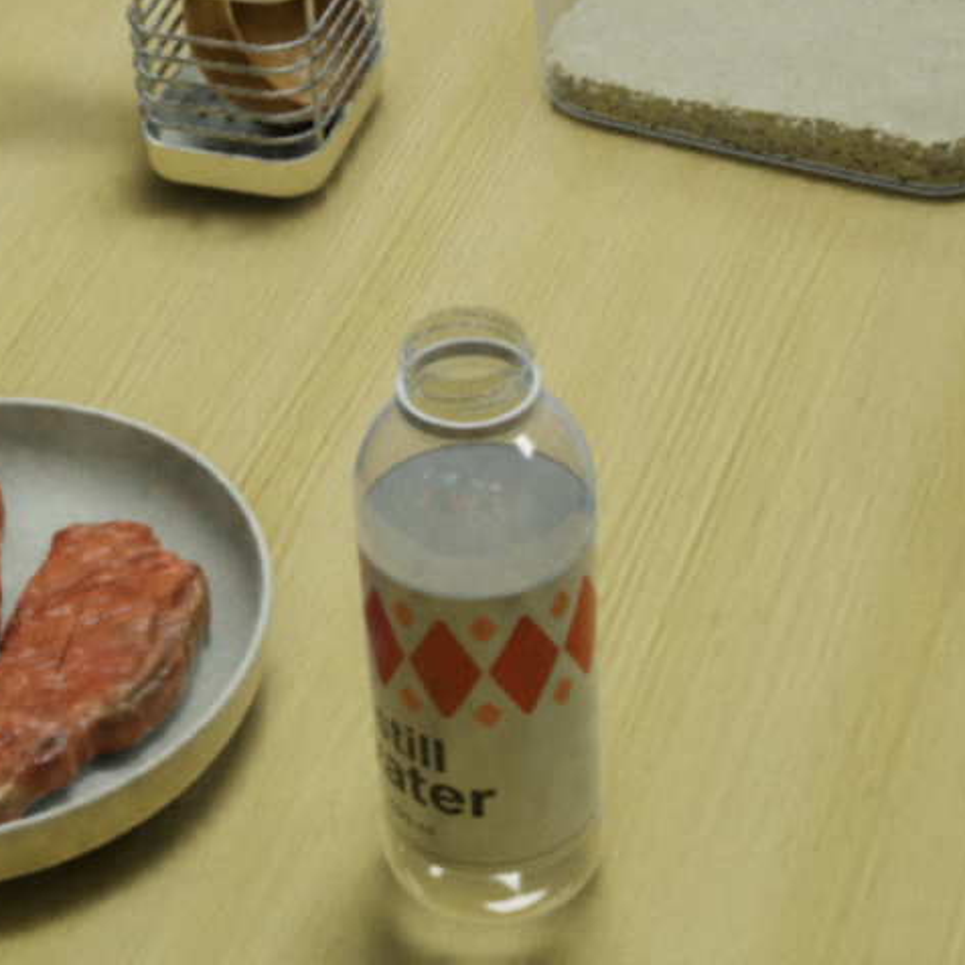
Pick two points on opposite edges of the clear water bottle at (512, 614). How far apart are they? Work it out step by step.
Real span: about 6.6 cm
Edge pixels: (363, 618), (599, 612)
Apparent span = sqrt((599 - 363)^2 + (618 - 612)^2) = 236 px
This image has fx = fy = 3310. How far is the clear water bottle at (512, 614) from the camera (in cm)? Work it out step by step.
Distance = focal length * real span / apparent span = 3310 * 6.6 / 236 = 92.6 cm
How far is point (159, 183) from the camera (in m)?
1.278
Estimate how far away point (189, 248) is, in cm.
124.3
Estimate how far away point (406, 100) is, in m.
1.312
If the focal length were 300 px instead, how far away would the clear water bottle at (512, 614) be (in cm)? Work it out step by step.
Distance = focal length * real span / apparent span = 300 * 6.6 / 236 = 8.4 cm
